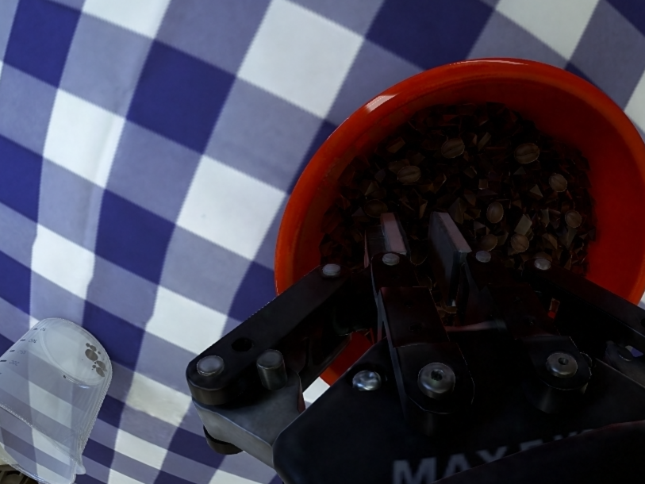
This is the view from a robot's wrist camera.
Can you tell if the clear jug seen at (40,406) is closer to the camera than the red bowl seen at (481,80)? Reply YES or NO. NO
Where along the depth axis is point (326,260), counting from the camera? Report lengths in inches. around 7.2 in
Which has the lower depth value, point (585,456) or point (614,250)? point (585,456)
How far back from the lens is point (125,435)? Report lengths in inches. around 11.6 in
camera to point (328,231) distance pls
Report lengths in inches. around 6.8 in
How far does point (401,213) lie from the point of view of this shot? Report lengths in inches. around 6.8 in
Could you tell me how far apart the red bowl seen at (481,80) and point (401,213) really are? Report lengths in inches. around 2.7 in
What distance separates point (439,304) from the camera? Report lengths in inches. around 7.4 in
